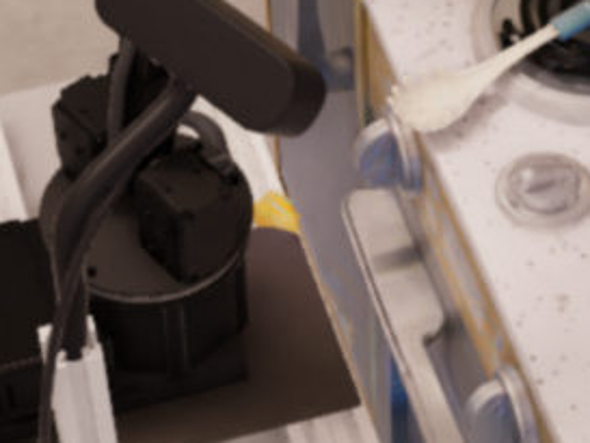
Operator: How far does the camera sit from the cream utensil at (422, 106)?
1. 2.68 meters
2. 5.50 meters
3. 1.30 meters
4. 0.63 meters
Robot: 3.
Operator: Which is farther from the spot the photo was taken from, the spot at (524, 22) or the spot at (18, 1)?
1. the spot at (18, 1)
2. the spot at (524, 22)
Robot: 1.
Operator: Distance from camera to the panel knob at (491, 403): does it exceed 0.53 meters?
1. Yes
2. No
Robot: 1.
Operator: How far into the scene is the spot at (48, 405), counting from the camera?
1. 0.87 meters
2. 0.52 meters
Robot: 1.
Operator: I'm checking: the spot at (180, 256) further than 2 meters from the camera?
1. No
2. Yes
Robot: 1.
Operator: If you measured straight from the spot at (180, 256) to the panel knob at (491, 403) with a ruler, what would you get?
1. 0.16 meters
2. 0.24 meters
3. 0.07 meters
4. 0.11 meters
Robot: 2.
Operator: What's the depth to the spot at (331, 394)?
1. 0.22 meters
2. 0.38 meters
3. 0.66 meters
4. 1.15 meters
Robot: 4.
